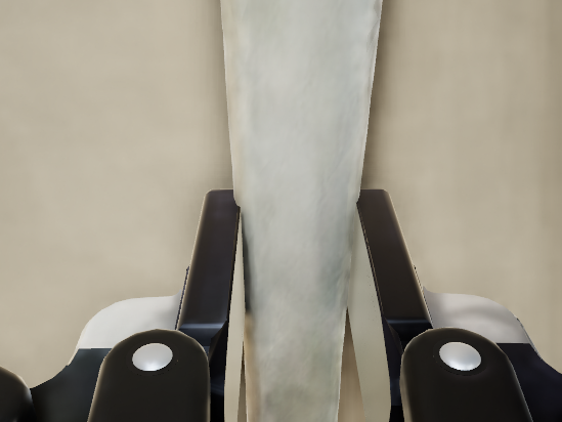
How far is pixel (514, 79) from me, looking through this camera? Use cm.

11.5cm

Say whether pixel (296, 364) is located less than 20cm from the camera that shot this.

Yes

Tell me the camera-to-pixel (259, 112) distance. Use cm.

9.1cm

